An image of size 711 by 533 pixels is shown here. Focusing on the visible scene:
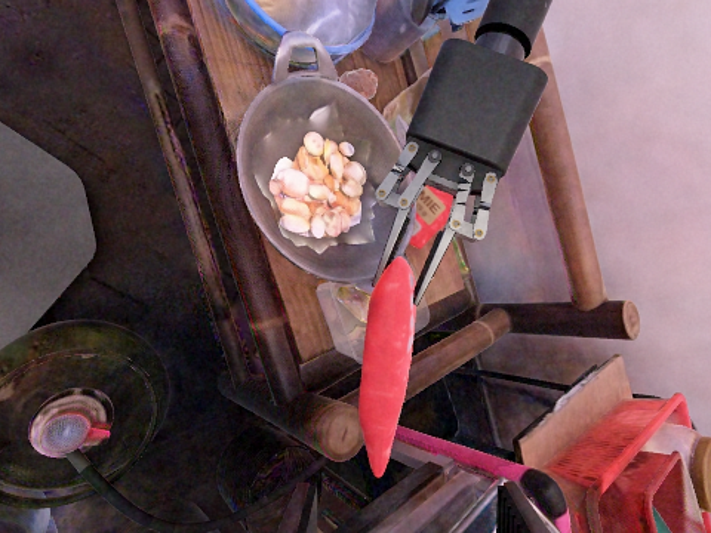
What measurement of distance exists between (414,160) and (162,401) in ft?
1.952

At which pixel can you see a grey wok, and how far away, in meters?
(304, 95), 0.554 meters

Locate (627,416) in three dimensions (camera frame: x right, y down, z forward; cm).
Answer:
(39.2, 21.6, 51.0)

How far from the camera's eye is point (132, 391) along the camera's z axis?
0.599m

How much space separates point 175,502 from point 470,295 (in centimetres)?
75.4

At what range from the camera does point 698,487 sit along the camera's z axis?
0.425 metres

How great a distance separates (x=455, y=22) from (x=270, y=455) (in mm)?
830

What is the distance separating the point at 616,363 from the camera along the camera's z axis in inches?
22.92

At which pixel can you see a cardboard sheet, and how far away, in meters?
(557, 427), 0.475 meters

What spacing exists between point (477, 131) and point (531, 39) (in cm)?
8.5

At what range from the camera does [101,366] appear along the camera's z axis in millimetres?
583

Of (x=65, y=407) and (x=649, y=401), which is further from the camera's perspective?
(x=649, y=401)

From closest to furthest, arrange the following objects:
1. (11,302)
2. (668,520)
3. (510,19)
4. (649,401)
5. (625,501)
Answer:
(510,19), (625,501), (668,520), (649,401), (11,302)

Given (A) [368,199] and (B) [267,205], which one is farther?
(A) [368,199]

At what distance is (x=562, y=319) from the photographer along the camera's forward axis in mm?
631

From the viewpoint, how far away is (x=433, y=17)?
612 millimetres

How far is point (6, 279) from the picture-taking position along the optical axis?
678 millimetres

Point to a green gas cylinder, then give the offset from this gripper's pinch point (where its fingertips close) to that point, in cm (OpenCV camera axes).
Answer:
(71, 361), offset (-43.7, 4.8, 41.6)

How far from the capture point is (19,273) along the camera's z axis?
689 millimetres

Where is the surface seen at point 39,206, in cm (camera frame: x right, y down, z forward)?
(-58.5, -11.2, 71.5)
